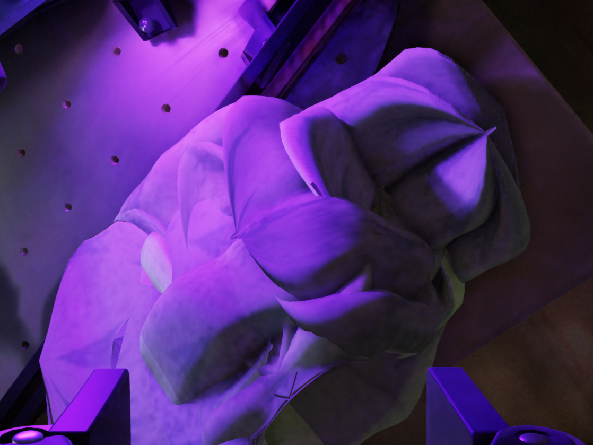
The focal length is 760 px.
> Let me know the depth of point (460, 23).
~0.350 m
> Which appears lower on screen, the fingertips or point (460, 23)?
the fingertips
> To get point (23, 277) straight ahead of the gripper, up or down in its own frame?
down
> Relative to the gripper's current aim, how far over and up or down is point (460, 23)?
right by 0.084 m / up by 0.111 m
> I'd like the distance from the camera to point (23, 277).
~0.435 m
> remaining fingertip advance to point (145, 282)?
~0.165 m
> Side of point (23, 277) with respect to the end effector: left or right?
left
